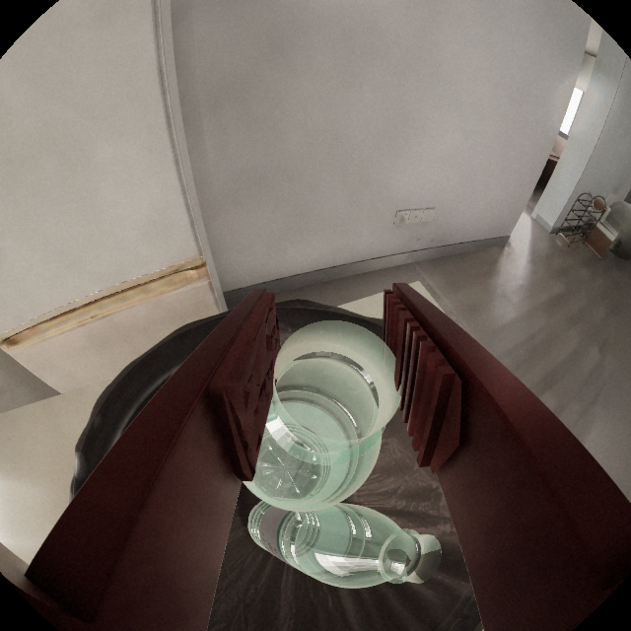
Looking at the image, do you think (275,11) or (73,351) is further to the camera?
(275,11)

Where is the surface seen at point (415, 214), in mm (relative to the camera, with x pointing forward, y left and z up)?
(1352, -529, 534)

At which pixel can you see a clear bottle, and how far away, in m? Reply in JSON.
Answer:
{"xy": [324, 462], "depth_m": 0.059}

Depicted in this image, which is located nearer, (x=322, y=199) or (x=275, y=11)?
(x=275, y=11)

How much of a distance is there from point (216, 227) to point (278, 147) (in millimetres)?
405

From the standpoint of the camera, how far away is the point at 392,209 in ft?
4.24

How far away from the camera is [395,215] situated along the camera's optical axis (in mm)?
1324

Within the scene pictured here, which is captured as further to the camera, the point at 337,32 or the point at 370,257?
the point at 370,257

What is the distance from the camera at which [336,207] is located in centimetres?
118.2

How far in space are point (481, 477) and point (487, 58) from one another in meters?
1.51

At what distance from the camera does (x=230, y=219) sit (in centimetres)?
104.8

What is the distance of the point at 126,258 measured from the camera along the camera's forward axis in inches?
14.10

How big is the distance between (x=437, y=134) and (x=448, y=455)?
137.5cm

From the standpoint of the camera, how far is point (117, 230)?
12.48 inches

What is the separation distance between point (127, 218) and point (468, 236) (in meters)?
1.93

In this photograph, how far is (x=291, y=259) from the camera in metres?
1.34

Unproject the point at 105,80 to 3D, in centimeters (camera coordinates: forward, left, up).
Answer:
(16.4, 22.8, 25.6)

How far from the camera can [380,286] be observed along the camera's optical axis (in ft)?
5.05
